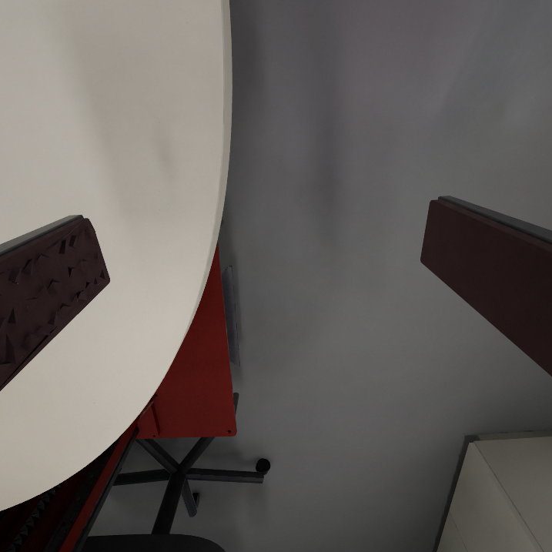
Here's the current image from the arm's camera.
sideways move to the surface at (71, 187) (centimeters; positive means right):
-10.2
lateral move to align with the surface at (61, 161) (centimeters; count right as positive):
-10.3
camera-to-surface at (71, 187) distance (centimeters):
16.4
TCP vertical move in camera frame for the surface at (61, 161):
up
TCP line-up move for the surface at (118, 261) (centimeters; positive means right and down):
(-8.8, 3.9)
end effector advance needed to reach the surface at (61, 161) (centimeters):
9.1
